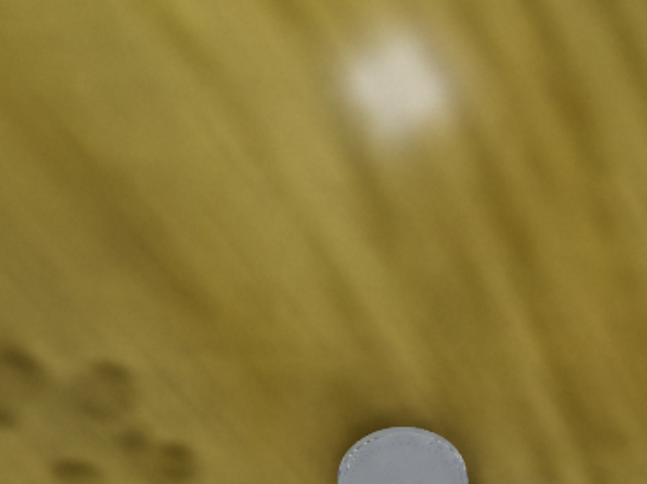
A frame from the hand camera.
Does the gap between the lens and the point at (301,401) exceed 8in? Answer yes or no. No
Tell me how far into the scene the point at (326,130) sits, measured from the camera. 10.4cm
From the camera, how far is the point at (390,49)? 10.0cm
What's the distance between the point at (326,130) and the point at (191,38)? 2.0cm
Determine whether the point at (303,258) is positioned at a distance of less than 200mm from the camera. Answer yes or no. Yes
